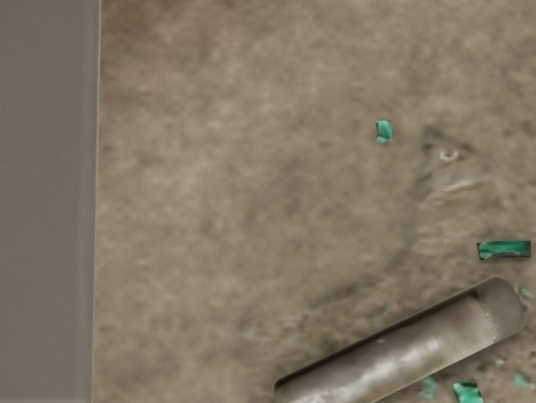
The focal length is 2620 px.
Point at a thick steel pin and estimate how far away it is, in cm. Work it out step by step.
Position in the image: (386, 361)
Endpoints: (385, 327), (412, 383)
Apparent size = sqrt((412 - 385)^2 + (383 - 327)^2) = 62 px
True size: about 3.5 cm
Distance from the camera = focal length * true size / apparent size = 2620 * 3.5 / 62 = 147.9 cm
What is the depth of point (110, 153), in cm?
160.2
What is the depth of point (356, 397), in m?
1.48
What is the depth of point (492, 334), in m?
1.51
